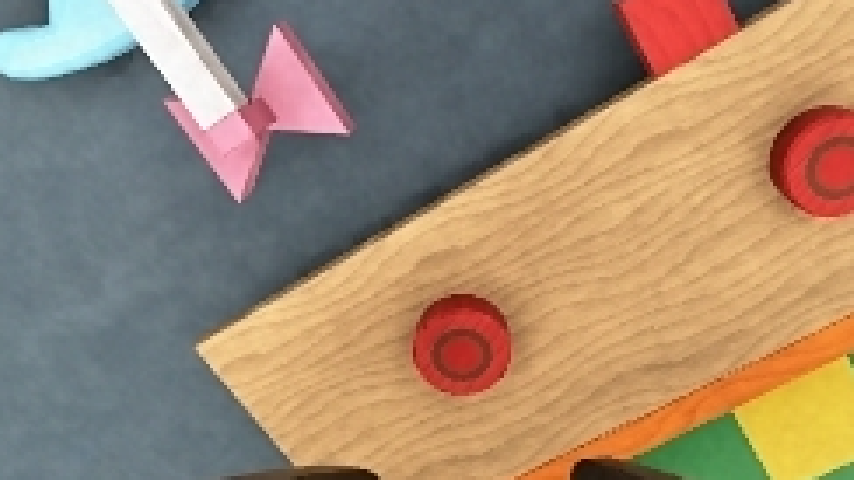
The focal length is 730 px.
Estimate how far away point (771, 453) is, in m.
0.216
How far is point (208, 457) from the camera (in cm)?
26.7
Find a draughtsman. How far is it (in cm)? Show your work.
Position in the image: (463, 366)
Edges: (462, 295), (462, 395)
Span in pixels = 395 - 295 = 100 px
Physical span ≈ 2.7 cm
Depth = focal length * physical span / span in pixels = 730 * 2.7 / 100 = 19.7 cm
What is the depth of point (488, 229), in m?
0.191
